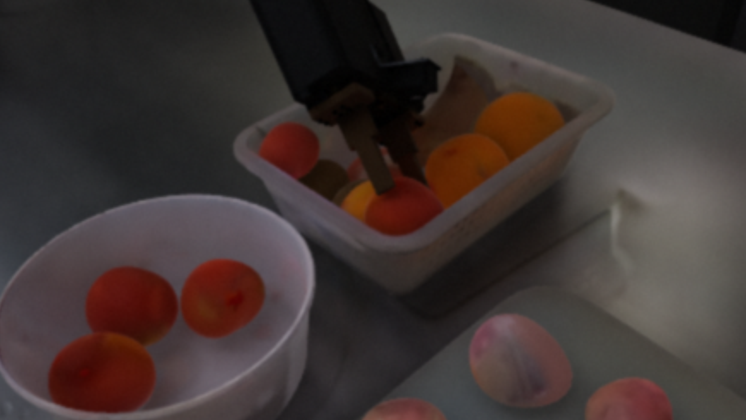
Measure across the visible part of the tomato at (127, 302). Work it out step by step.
Actual size ≈ 5.7 cm
Edge pixels: (89, 291), (176, 317)
Apparent size = sqrt((176 - 89)^2 + (317 - 291)^2) = 91 px
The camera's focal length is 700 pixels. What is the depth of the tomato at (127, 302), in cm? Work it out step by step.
Depth = focal length * actual size / apparent size = 700 * 5.7 / 91 = 43.8 cm
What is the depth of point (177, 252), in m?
0.513
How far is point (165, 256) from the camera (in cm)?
51.1
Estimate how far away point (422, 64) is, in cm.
47.0
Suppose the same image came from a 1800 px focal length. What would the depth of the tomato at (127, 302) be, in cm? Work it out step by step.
Depth = focal length * actual size / apparent size = 1800 * 5.7 / 91 = 112.7 cm
